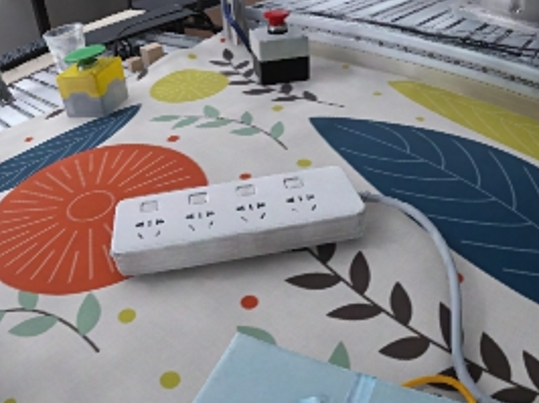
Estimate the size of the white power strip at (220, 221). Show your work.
True size: about 21.8 cm
Edges: (111, 240), (368, 197)
Size in pixels = sqrt((368 - 111)^2 + (240 - 197)^2) = 261 px
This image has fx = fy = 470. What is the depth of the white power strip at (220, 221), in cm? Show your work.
Depth = focal length * true size / size in pixels = 470 * 21.8 / 261 = 39.3 cm
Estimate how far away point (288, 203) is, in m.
0.379
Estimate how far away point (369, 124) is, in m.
0.533
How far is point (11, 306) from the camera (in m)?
0.355
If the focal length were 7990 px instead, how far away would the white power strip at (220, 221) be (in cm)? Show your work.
Depth = focal length * true size / size in pixels = 7990 * 21.8 / 261 = 667.4 cm
